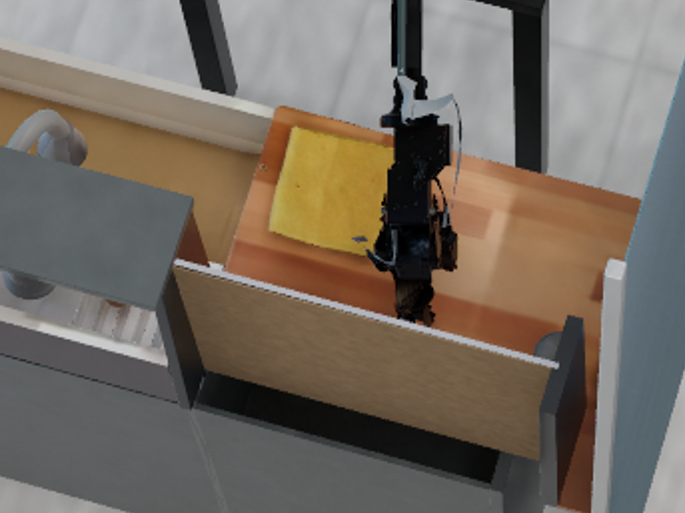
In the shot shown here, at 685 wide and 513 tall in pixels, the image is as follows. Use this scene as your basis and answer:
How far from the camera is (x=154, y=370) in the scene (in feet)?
9.099

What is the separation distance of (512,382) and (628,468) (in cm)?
22.9

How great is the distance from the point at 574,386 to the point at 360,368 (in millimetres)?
193

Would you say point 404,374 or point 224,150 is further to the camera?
point 224,150

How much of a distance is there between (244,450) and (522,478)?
265mm

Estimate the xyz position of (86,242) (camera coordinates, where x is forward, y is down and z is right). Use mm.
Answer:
(2603, -12, -211)

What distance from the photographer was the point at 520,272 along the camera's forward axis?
2863mm

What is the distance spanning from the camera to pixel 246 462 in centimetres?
296.8

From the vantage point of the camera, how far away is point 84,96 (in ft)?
9.952

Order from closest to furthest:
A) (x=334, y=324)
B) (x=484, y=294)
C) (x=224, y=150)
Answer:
(x=334, y=324)
(x=484, y=294)
(x=224, y=150)

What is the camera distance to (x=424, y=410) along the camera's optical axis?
276.8 cm

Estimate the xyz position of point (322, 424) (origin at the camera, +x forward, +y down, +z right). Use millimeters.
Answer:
(3083, 164, -20)

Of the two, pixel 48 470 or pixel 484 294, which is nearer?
pixel 484 294

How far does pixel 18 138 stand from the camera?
2691mm

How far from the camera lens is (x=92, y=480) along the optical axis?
3.219 m

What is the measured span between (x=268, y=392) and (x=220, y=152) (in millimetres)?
245

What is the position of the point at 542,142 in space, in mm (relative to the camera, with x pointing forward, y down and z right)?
(3339, -121, 212)

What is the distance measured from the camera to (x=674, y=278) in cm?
271.1

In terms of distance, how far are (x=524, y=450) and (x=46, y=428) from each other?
0.534m

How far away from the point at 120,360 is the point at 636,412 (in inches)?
17.99

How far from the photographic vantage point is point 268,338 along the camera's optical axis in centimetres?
270.8

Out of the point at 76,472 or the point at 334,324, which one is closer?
the point at 334,324

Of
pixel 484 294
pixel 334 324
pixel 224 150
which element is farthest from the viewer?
pixel 224 150
